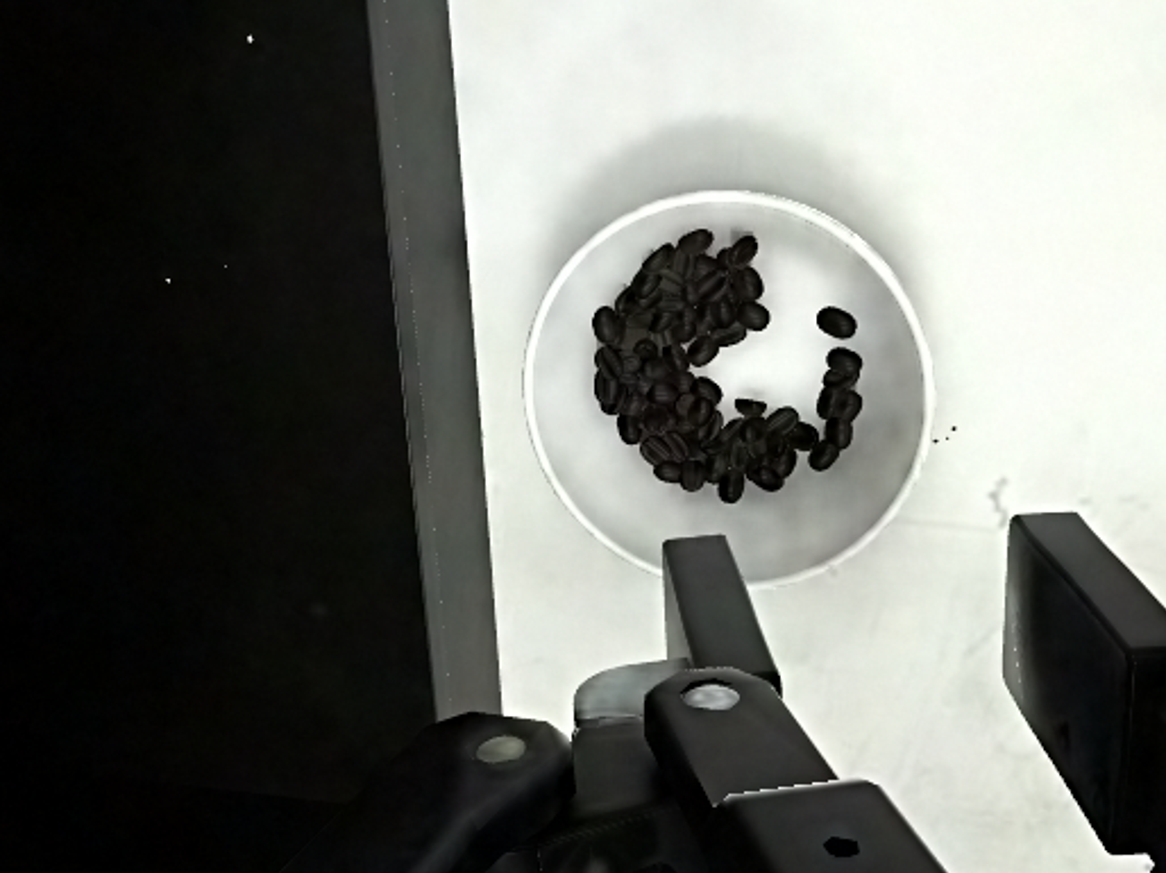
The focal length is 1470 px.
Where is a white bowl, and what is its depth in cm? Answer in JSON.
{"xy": [568, 418], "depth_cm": 44.9}
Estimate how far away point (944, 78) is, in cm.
40.8
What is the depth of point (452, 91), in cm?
45.1
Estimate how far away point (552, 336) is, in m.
0.432
